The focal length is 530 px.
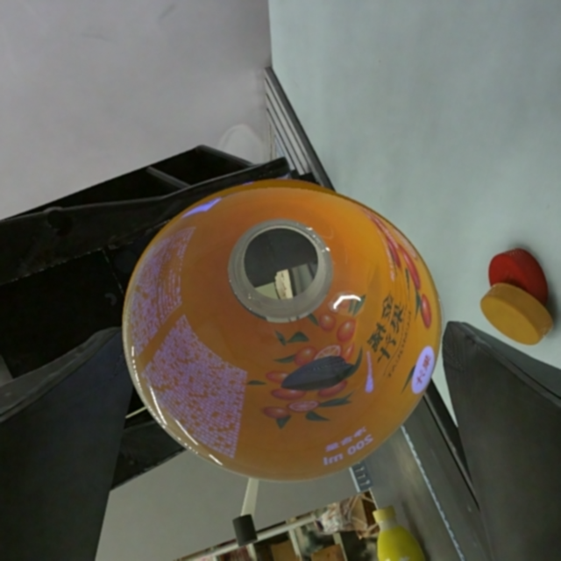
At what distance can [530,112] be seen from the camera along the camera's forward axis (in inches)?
10.47

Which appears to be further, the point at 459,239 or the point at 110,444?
the point at 459,239

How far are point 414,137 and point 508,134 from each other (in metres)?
0.12

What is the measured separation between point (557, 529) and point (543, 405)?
0.02 m

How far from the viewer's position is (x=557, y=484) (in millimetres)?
85

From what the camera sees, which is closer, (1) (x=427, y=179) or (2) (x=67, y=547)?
(2) (x=67, y=547)

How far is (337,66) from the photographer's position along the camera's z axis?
510 mm

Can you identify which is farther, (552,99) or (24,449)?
(552,99)

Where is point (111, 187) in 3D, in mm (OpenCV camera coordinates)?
(-65, -36, 206)

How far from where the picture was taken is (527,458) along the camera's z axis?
0.317ft

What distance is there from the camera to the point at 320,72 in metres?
0.57

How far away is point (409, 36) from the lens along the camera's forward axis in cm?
36.1

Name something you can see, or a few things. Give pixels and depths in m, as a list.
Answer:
- orange bottle cap (508,305): 0.291 m

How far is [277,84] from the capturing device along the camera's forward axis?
0.81 meters

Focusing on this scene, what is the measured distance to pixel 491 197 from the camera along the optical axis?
321mm

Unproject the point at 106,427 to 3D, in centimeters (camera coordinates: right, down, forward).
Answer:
(-4.3, 3.6, 13.0)

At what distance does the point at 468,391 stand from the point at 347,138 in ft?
1.48

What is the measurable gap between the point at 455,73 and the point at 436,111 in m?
0.04
